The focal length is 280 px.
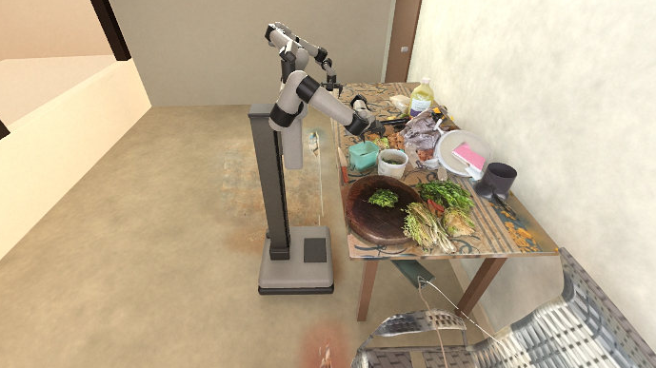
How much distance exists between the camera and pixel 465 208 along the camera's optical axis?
1.337 metres

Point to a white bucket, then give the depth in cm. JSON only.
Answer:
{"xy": [385, 170], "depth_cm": 147.9}

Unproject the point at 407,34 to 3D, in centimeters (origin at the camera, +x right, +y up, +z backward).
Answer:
(78.3, 150.0, -287.0)

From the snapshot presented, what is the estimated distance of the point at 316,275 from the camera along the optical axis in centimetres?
178.5

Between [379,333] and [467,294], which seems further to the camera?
[467,294]

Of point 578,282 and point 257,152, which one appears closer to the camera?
point 578,282

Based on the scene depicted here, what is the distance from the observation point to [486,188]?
140.2 cm

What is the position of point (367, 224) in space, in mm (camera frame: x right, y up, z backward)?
(163, -169, -1200)

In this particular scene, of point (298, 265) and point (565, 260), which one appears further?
point (298, 265)

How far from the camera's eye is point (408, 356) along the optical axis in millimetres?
1280

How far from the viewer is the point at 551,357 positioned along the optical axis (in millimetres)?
1042

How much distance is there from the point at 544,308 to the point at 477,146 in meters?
0.808

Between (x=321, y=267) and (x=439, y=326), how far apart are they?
817mm

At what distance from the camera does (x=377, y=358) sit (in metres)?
1.256

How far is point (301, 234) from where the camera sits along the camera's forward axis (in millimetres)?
2032

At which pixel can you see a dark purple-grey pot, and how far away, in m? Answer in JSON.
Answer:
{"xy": [506, 176], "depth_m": 1.430}

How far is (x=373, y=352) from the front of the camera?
1273 mm

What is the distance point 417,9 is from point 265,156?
2.186 metres

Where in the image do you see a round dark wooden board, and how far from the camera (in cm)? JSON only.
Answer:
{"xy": [356, 210], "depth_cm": 126.4}

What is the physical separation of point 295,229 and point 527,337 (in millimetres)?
1388
